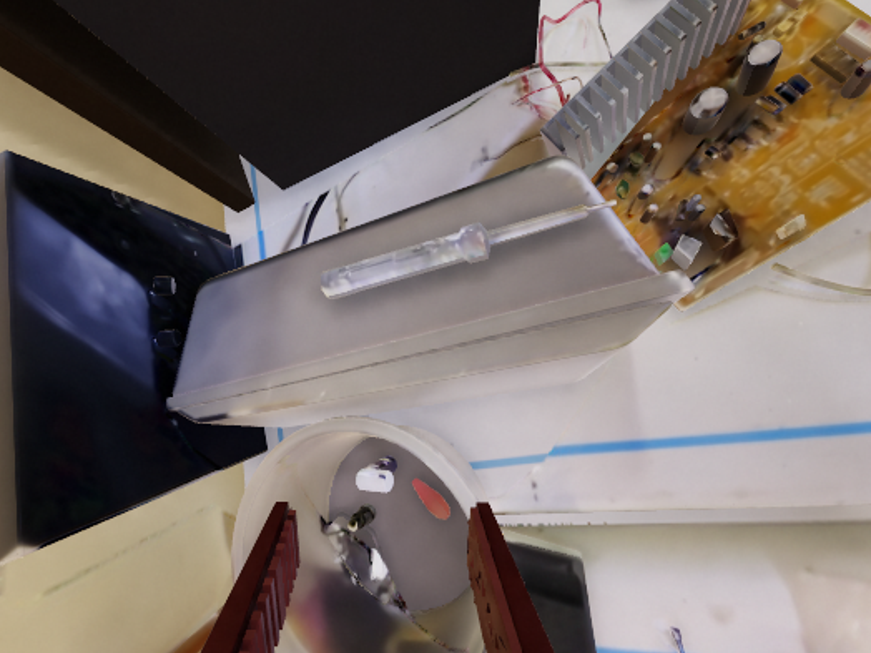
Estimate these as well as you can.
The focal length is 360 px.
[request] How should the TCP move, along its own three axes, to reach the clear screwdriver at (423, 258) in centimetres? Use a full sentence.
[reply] I can touch the clear screwdriver at (423, 258) with my fingertips by moving 1.8 centimeters right, 7.9 centimeters up and 7.6 centimeters forward.
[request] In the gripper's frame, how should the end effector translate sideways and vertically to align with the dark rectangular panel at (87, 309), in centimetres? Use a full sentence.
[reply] The in-plane displacement from the gripper axis to the dark rectangular panel at (87, 309) amounts to 16.9 centimeters left and 4.8 centimeters up.
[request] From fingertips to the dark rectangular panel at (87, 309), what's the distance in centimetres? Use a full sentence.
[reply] Right now, the dark rectangular panel is 20.6 centimeters from the gripper tips.
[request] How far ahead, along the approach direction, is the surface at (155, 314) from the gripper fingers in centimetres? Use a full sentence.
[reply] The along-axis distance from the fingertips to the surface at (155, 314) works out to 14.5 centimeters.
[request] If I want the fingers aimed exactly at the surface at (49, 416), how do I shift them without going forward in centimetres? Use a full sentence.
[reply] The end effector points straight at the surface at (49, 416) after shifting 16.2 centimeters left and 0.5 centimeters up.
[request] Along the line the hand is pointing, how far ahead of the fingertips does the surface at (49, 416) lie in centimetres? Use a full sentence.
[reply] The surface at (49, 416) lies ahead of the gripper tips, along the gripper axis, by 6.4 centimeters.
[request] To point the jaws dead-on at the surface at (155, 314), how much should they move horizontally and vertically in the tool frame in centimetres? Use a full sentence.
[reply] Lining the jaws up with the surface at (155, 314) requires a translation of 15.6 centimeters left and 3.6 centimeters up.
